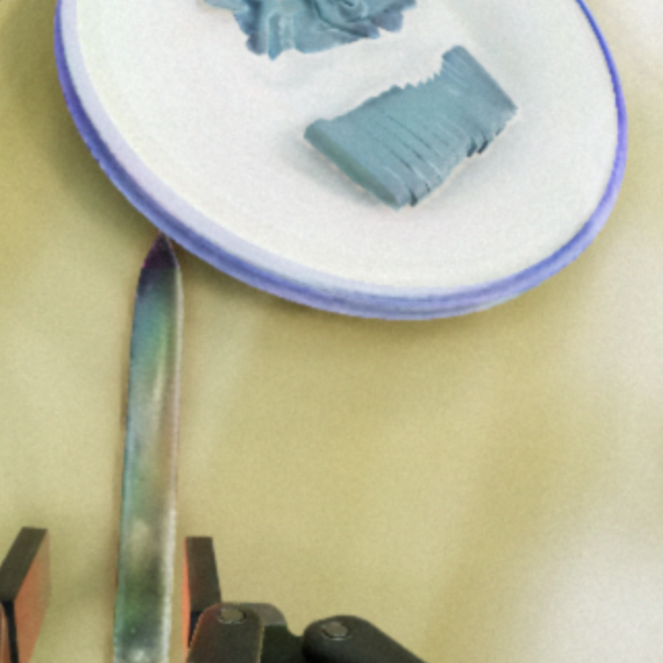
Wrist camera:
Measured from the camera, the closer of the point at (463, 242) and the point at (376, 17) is the point at (463, 242).
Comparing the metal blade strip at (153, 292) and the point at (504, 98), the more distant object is the point at (504, 98).
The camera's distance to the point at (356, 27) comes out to 22 cm.
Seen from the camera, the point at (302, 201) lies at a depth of 19 cm.
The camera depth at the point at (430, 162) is 20 cm.
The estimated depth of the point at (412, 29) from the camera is 23 cm.
